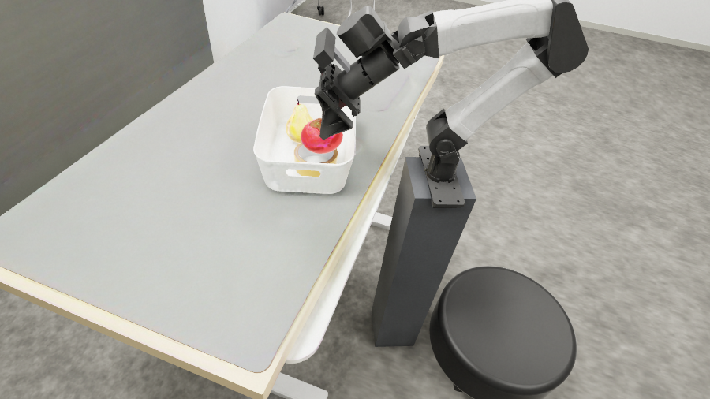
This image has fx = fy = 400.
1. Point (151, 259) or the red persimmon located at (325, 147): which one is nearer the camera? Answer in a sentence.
Point (151, 259) is in front.
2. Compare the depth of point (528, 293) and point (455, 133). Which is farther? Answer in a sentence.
It's point (528, 293).
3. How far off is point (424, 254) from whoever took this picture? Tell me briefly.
Maybe 104.7 centimeters.
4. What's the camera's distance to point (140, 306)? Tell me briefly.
About 66.2 centimeters from the camera.
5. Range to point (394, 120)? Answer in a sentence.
The depth is 108.7 centimeters.
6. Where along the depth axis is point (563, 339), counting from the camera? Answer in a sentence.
It's 128.8 centimeters away.
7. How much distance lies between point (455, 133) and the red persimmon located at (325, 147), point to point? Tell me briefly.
Around 26.5 centimeters.
